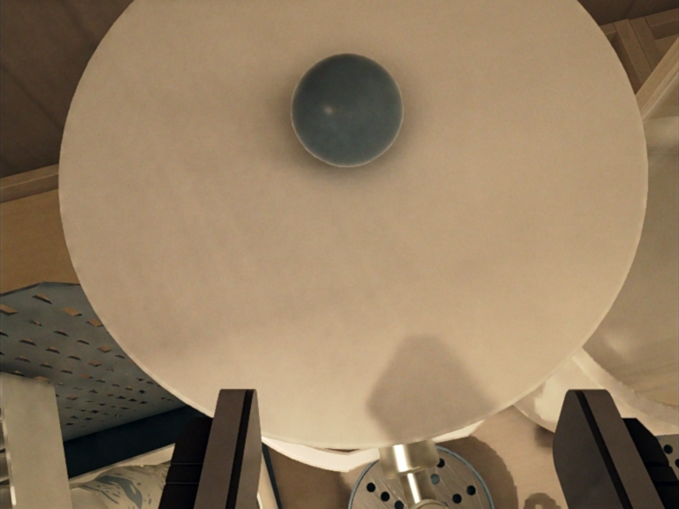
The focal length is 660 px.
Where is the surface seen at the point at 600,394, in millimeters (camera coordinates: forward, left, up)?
(126, -50, -27)

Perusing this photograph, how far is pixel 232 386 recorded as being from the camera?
0.615 ft

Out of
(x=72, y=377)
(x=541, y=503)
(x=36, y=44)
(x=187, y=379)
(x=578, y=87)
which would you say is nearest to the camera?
(x=187, y=379)

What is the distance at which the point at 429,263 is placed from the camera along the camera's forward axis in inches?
7.71

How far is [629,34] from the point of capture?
67.6 cm

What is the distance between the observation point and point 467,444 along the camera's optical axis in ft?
1.953

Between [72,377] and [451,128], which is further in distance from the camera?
[72,377]

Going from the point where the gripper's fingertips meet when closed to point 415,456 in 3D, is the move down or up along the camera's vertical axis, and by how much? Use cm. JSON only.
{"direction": "down", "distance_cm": 7.6}

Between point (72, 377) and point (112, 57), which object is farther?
point (72, 377)

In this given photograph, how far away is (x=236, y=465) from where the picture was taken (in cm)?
11.3

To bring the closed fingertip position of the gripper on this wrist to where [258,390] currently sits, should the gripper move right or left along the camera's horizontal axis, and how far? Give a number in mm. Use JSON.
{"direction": "left", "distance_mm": 37}

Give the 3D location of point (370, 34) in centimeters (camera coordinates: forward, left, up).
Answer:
(21.9, -1.0, 7.3)

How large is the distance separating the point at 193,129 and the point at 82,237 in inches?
1.89

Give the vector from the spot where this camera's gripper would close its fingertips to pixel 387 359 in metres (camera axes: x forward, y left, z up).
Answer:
(0.054, 0.001, 0.005)

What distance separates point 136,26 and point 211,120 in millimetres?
45

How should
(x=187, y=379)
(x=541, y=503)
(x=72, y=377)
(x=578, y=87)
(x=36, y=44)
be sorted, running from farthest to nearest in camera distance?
(x=541, y=503)
(x=36, y=44)
(x=72, y=377)
(x=578, y=87)
(x=187, y=379)

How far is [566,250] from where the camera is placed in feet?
0.641

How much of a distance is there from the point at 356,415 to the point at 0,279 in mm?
589

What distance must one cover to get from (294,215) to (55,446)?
23.6 centimetres

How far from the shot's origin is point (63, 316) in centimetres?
28.3

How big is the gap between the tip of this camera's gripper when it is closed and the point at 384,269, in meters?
0.069

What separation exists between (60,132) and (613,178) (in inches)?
21.36

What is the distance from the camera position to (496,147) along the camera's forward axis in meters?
0.206

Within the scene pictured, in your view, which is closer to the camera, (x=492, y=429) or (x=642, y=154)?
(x=642, y=154)

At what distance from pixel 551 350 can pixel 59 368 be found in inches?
10.86

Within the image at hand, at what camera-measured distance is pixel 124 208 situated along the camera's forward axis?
0.204 meters

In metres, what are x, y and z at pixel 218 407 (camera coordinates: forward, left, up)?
(0.123, 0.022, -0.029)
